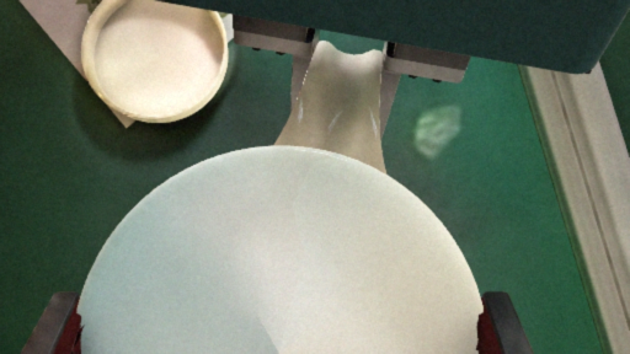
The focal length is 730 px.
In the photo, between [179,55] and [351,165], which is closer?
[351,165]

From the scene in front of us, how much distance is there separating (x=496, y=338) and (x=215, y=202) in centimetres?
6.1

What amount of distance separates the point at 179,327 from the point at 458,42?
0.123 meters

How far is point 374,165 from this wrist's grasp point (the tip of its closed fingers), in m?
0.072

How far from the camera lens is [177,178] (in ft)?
0.485

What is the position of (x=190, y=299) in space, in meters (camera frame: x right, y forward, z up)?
(-0.025, 0.143, -0.024)

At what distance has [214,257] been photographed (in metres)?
0.144

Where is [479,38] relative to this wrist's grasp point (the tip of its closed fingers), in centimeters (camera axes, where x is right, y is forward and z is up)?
(5.5, 6.0, 7.3)

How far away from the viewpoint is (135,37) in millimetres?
414

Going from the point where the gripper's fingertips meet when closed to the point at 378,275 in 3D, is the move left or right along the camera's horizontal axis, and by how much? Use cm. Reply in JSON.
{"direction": "right", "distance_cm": 2.0}

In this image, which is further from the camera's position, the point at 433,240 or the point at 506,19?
the point at 506,19

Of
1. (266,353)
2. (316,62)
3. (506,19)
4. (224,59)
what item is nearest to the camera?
(266,353)

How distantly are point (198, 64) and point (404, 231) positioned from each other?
28.8 cm

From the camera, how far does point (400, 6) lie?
0.209 metres

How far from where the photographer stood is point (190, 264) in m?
0.144

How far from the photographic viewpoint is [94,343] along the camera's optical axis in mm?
143

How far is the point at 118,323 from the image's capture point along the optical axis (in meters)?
0.143

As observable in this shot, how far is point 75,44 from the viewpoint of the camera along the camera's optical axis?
415 millimetres

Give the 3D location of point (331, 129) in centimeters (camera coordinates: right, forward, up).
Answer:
(0.5, 22.0, 1.4)

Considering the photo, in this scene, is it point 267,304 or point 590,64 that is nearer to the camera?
point 267,304

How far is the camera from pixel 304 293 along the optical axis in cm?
14.3

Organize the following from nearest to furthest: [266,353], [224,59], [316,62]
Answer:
[266,353]
[316,62]
[224,59]

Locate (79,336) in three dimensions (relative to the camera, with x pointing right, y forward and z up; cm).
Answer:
(-4.6, 14.1, -3.1)

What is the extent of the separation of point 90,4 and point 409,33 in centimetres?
26.2

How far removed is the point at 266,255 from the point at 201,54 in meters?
0.286

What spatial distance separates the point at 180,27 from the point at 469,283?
0.309 meters
